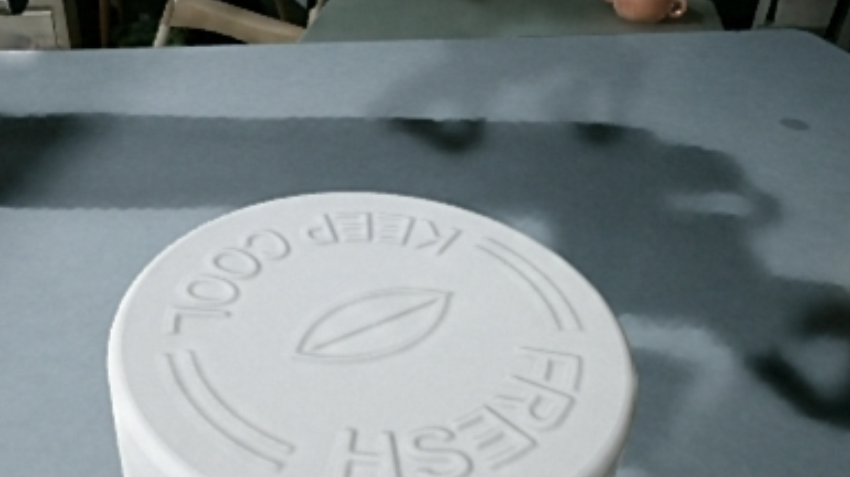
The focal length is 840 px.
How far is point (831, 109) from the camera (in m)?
0.62
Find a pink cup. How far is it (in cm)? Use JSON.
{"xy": [636, 3], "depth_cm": 152.4}
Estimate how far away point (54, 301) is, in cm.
39.5
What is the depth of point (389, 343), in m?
0.06
